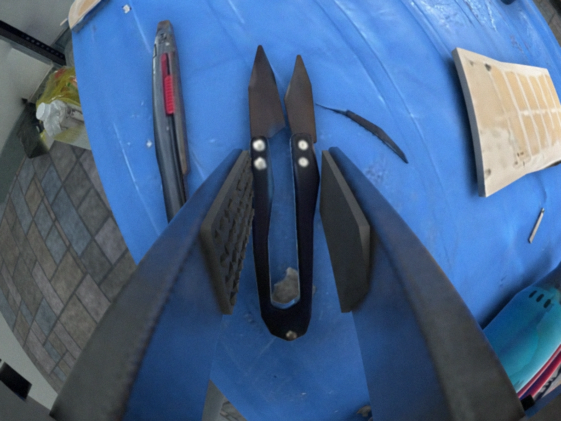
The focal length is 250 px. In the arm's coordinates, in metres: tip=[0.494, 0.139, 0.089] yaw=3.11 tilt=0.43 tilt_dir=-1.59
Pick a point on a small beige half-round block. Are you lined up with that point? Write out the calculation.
Small beige half-round block: pixel (91, 9)
Where the gripper would land: (286, 183)
Error right in the image ≈ -0.135 m
Error up in the image ≈ 0.134 m
Image right, in the arm's axes = (cos(yaw), sin(yaw)) = (cos(3.11), sin(3.11)) = (-1.000, 0.032)
Image up, in the arm's axes = (-sin(yaw), cos(yaw)) = (-0.032, -1.000)
Move = error right * image right + error up * image up = -0.135 * (-1.000, 0.032) + 0.134 * (-0.032, -1.000) = (0.131, -0.138) m
Target = tip + move = (0.494, 0.139) + (0.131, -0.138) = (0.625, 0.001) m
Length of the move = sqrt(0.131^2 + (-0.138)^2) = 0.190 m
Lined up (within 0.02 m)? 0.190 >= 0.02, so no
